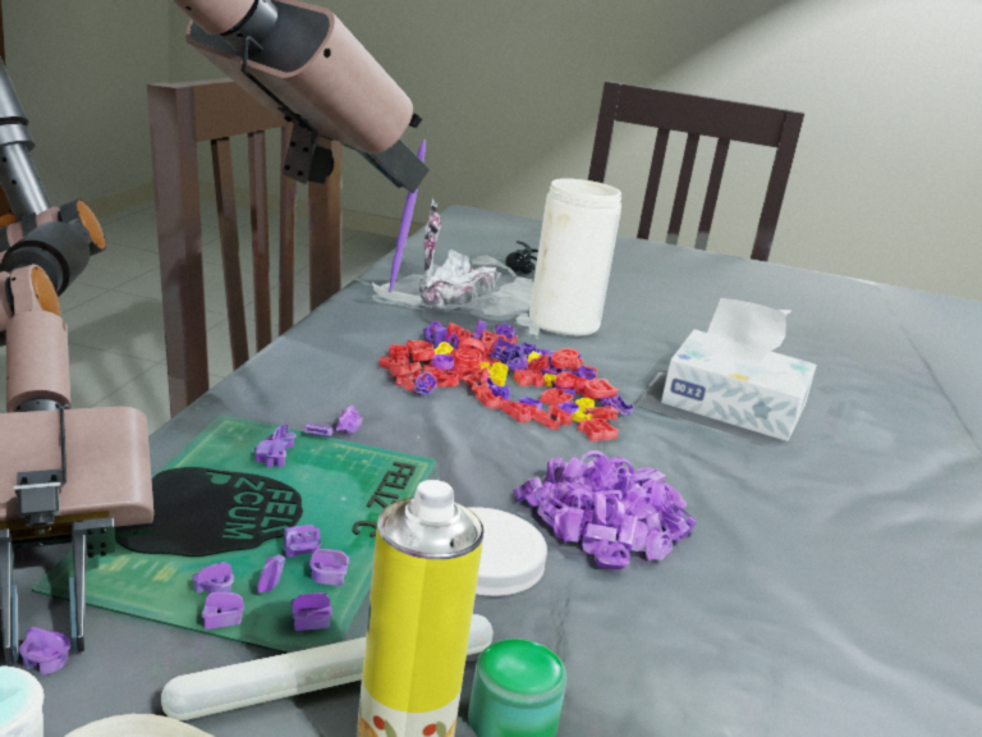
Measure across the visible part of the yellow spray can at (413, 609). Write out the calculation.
Actual size ~ 5.6 cm
Edges: (369, 605), (471, 615)
Size in the image = sqrt((471 - 369)**2 + (615 - 605)**2) = 102 px
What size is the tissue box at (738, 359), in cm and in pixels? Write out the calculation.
Actual size ~ 15.4 cm
Edges: (683, 343), (811, 382)
Size in the image = sqrt((811 - 683)**2 + (382 - 343)**2) = 134 px
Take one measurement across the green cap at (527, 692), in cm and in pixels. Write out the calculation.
Actual size ~ 5.7 cm
Edges: (473, 683), (563, 698)
Size in the image = sqrt((563 - 473)**2 + (698 - 683)**2) = 91 px
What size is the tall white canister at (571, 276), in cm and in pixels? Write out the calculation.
Actual size ~ 21.3 cm
Edges: (563, 334), (587, 180)
Size in the image = sqrt((587 - 563)**2 + (334 - 180)**2) = 156 px
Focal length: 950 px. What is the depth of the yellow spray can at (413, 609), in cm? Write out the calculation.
Distance from the camera = focal length * actual size / size in the image = 950 * 5.6 / 102 = 52.2 cm
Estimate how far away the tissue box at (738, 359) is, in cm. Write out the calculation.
Distance from the camera = focal length * actual size / size in the image = 950 * 15.4 / 134 = 109.2 cm
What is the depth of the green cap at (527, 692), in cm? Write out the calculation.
Distance from the camera = focal length * actual size / size in the image = 950 * 5.7 / 91 = 59.5 cm
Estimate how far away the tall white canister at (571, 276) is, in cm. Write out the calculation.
Distance from the camera = focal length * actual size / size in the image = 950 * 21.3 / 156 = 129.7 cm
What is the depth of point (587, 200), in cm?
120.9
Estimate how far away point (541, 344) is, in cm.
124.1
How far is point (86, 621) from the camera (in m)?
0.654
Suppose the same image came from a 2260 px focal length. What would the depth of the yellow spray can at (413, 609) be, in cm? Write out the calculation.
Distance from the camera = focal length * actual size / size in the image = 2260 * 5.6 / 102 = 124.1 cm
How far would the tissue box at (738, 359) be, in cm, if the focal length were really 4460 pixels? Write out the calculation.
Distance from the camera = focal length * actual size / size in the image = 4460 * 15.4 / 134 = 512.6 cm
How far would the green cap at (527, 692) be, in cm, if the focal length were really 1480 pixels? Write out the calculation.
Distance from the camera = focal length * actual size / size in the image = 1480 * 5.7 / 91 = 92.7 cm
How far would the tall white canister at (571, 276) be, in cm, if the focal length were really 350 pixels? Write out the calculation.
Distance from the camera = focal length * actual size / size in the image = 350 * 21.3 / 156 = 47.8 cm
